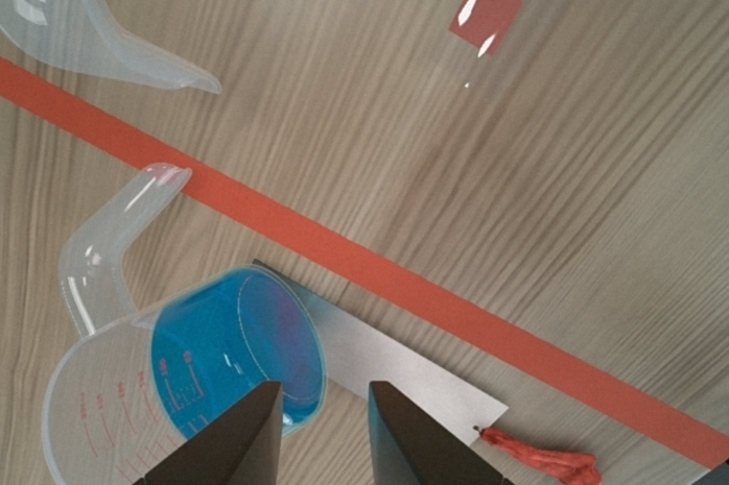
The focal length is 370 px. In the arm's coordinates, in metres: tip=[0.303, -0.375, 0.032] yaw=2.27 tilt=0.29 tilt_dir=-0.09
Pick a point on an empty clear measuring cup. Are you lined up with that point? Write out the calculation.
Empty clear measuring cup: at (76, 18)
Spot straight below the gripper: (372, 235)
Error right in the image ~ -0.079 m
Error up in the image ~ 0.083 m
Image right, in the arm's axes = (cos(yaw), sin(yaw)) = (cos(2.27), sin(2.27)) = (-0.644, 0.765)
Image up, in the arm's axes = (-sin(yaw), cos(yaw)) = (-0.765, -0.644)
Move = error right * image right + error up * image up = -0.079 * (-0.644, 0.765) + 0.083 * (-0.765, -0.644) = (-0.013, -0.114) m
New position = tip + move = (0.303, -0.375) + (-0.013, -0.114) = (0.290, -0.489) m
Length of the move = sqrt((-0.013)**2 + (-0.114)**2) = 0.115 m
Lined up (within 0.02 m)? 0.115 >= 0.02, so no
